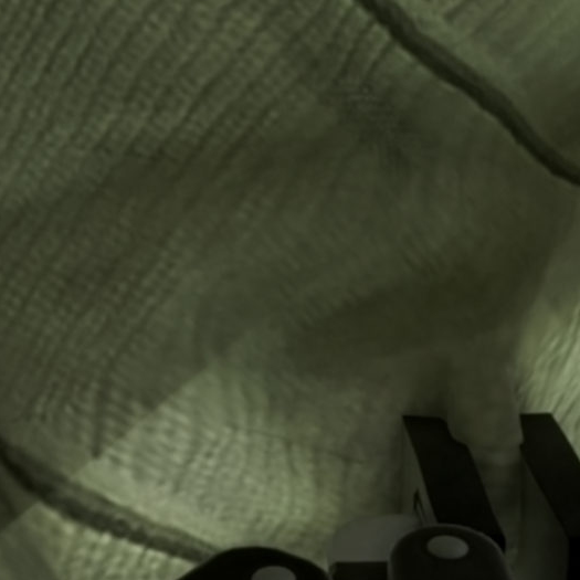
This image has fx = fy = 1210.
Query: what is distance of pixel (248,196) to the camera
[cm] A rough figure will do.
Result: Pixel (248,196) sits about 17 centimeters away.
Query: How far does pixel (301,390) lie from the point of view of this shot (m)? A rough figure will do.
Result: It's 0.16 meters away.
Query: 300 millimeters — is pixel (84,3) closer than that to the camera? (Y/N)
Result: Y
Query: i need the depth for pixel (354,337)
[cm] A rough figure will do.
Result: That's 17 centimeters.
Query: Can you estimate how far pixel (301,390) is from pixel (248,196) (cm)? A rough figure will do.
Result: Estimated: 3 centimeters.
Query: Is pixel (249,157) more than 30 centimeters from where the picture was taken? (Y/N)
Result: N
